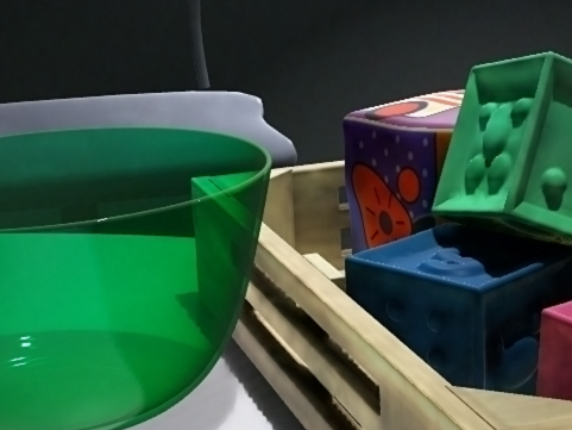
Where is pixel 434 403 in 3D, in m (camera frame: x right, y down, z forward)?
(0.036, 0.046, 0.329)

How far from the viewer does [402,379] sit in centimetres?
34.8

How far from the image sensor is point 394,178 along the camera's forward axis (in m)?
0.523

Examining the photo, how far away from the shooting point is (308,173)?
584mm

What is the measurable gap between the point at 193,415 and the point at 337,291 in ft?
0.269

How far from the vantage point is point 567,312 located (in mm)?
378

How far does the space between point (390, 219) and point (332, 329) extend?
0.442 ft

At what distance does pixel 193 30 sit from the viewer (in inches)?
74.95

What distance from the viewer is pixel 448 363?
0.413m

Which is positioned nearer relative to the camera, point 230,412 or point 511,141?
point 511,141

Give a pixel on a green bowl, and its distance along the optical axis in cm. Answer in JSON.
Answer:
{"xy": [41, 250], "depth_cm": 38.9}

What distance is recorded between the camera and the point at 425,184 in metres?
0.505

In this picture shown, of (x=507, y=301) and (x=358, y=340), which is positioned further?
(x=507, y=301)

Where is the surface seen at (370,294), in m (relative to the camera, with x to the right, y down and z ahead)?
(0.027, 0.025, 0.431)

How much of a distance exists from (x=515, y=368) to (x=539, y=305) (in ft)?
0.072

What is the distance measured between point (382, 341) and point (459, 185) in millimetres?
99

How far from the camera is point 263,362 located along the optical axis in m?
0.492

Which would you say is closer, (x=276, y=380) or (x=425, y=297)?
(x=425, y=297)
